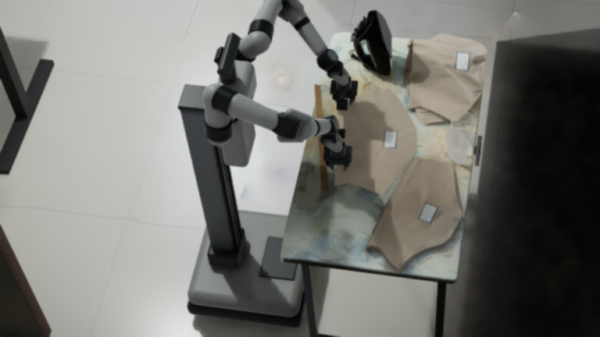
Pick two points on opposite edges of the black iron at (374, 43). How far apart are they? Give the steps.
Actual span ≈ 14.7 cm
Endpoints: (353, 43), (391, 43)
Span in pixels = 391 - 353 = 38 px
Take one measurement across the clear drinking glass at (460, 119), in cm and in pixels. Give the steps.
Actual span ≈ 9.7 cm
Endpoints: (453, 114), (474, 130)
Span in pixels = √((474 - 453)² + (130 - 114)²) = 26 px
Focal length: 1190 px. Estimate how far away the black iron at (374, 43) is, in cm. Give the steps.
Depth = focal length × actual span / span in pixels = 1190 × 14.7 / 38 = 460.3 cm
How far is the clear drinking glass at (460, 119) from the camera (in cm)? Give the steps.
Depth = focal length × actual span / span in pixels = 1190 × 9.7 / 26 = 444.0 cm
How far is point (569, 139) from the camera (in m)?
5.530
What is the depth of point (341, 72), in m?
4.377
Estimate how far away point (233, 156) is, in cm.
432.3
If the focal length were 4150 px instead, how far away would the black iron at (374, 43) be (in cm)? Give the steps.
Depth = focal length × actual span / span in pixels = 4150 × 14.7 / 38 = 1605.4 cm
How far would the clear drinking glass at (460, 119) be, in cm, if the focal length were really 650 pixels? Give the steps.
Depth = focal length × actual span / span in pixels = 650 × 9.7 / 26 = 242.5 cm
